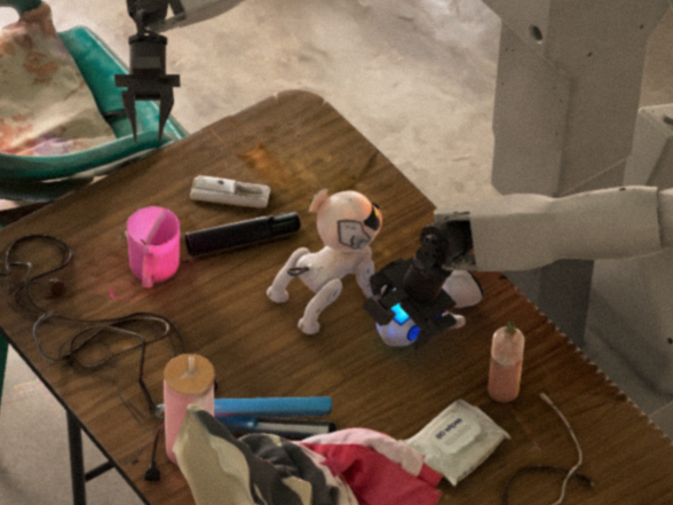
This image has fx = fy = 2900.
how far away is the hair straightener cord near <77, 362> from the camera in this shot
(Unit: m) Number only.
4.46
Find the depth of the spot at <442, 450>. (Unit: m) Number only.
4.33
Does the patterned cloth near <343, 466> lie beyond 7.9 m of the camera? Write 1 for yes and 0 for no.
0
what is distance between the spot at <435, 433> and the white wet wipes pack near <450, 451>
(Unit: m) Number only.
0.04
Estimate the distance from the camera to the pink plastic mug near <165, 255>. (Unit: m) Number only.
4.53
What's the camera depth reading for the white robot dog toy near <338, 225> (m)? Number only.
4.40
